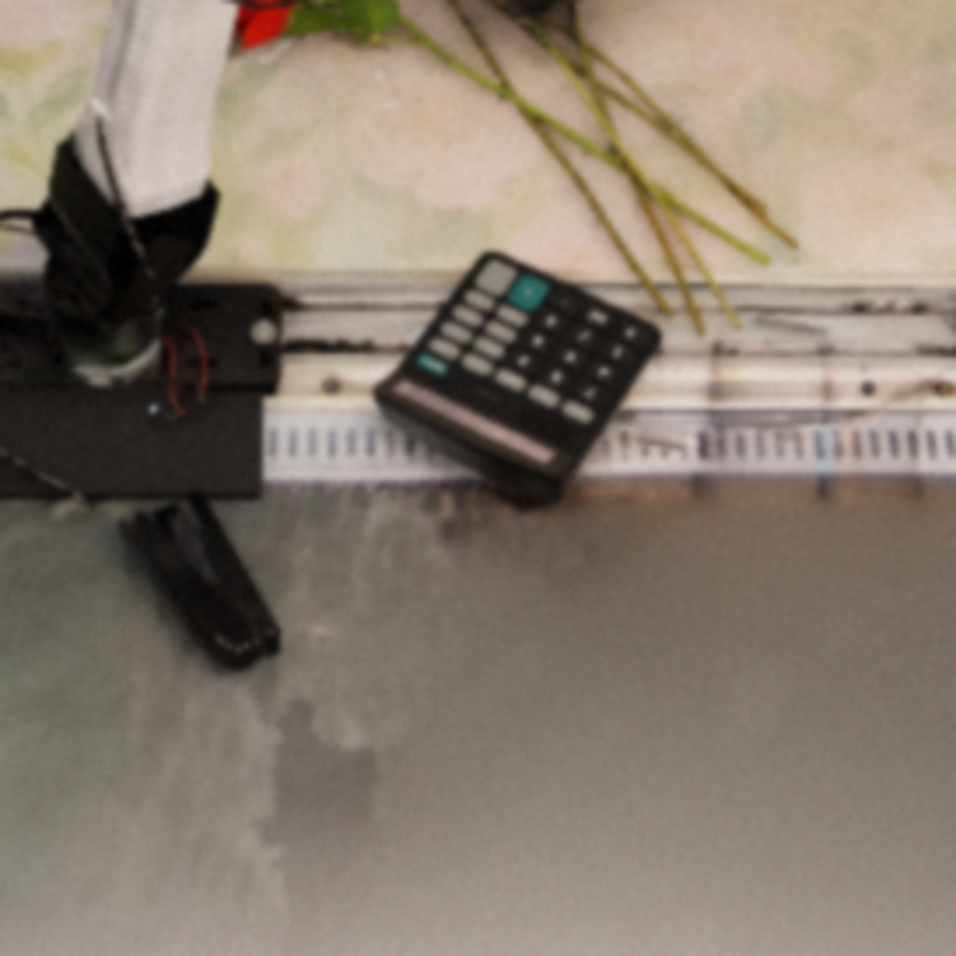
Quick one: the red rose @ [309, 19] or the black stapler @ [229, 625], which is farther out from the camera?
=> The red rose.
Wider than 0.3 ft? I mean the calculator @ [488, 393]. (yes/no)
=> Yes.
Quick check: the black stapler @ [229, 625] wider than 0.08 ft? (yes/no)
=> Yes.
